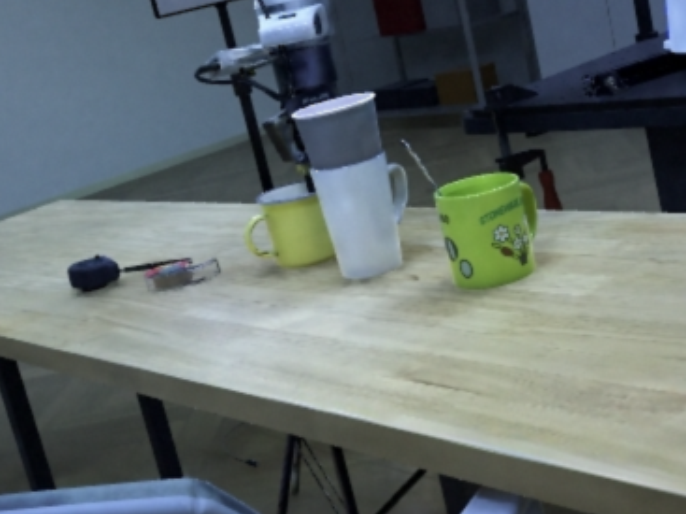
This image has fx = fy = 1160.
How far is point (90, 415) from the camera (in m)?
3.076
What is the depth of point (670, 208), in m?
1.559
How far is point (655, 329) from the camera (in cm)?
92.8
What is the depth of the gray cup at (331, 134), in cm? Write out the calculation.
Actual span ≈ 8.2 cm
Endpoints: (303, 143), (377, 122)
Apparent span = √((377 - 303)² + (143 - 122)²) = 77 px
Depth = focal length · actual span / apparent span = 1160 · 8.2 / 77 = 123.5 cm
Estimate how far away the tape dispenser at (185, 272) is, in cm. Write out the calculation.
Actual span ≈ 9.0 cm
Endpoints: (145, 280), (219, 267)
Apparent span = √((219 - 145)² + (280 - 267)²) = 75 px
Depth = focal length · actual span / apparent span = 1160 · 9.0 / 75 = 139.2 cm
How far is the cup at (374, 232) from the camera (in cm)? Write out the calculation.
Actual span ≈ 12.6 cm
Endpoints: (355, 164), (386, 273)
Apparent span = √((386 - 355)² + (273 - 164)²) = 113 px
Depth = focal length · actual span / apparent span = 1160 · 12.6 / 113 = 129.3 cm
